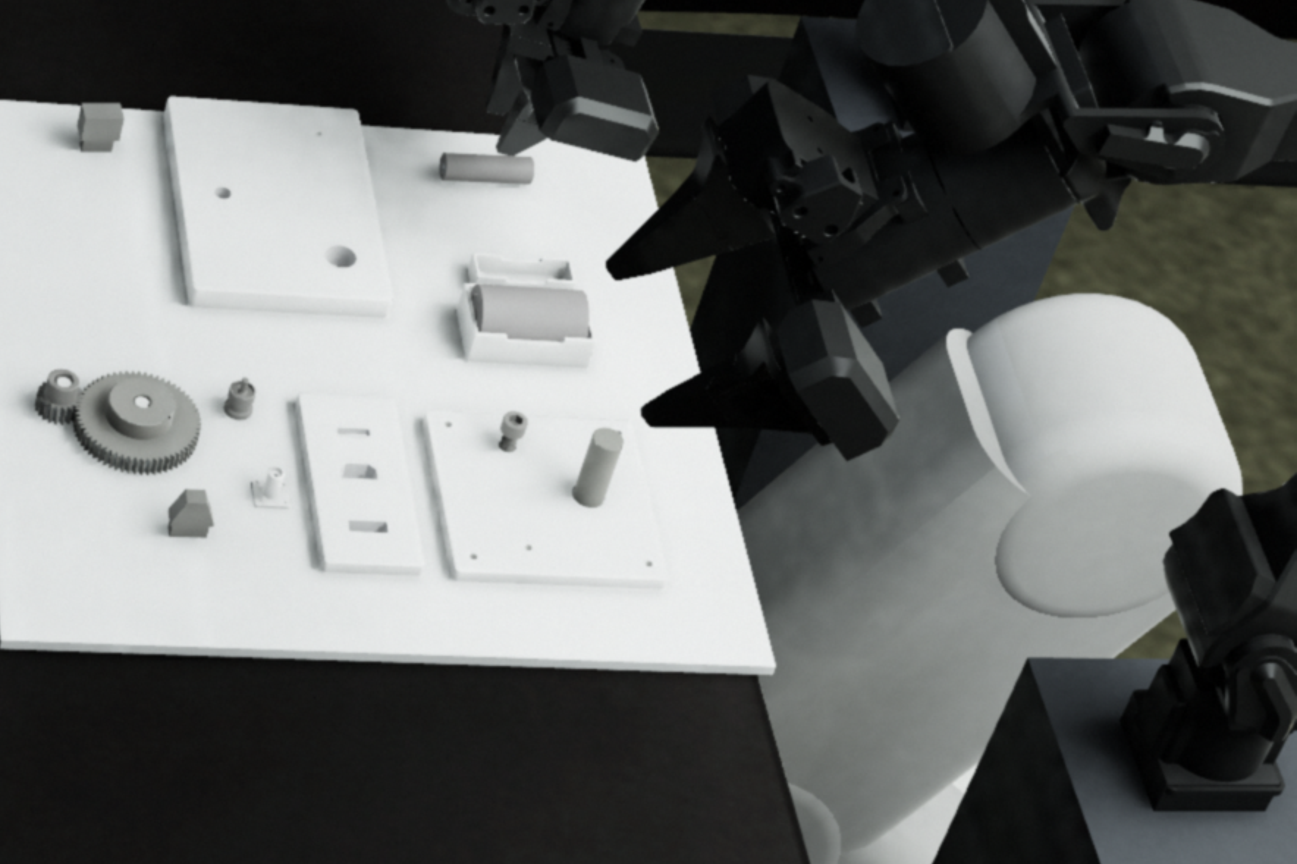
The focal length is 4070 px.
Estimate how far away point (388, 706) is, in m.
1.94
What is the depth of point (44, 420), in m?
2.01
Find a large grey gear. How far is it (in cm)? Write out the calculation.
Location: (116, 418)
Opposite edges: (74, 407), (197, 438)
Size in the image = sqrt((197 - 74)**2 + (438 - 407)**2) = 127 px
Actual size ~ 6.2 cm
Depth = focal length * actual size / size in the image = 4070 * 6.2 / 127 = 198.7 cm
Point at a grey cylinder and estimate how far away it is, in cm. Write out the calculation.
Location: (471, 172)
Opposite edges: (438, 166), (533, 170)
Size in the image = sqrt((533 - 438)**2 + (170 - 166)**2) = 95 px
Actual size ~ 5.2 cm
Depth = focal length * actual size / size in the image = 4070 * 5.2 / 95 = 222.8 cm
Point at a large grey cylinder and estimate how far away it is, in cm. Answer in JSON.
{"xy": [518, 316], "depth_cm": 210.8}
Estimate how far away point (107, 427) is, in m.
2.00
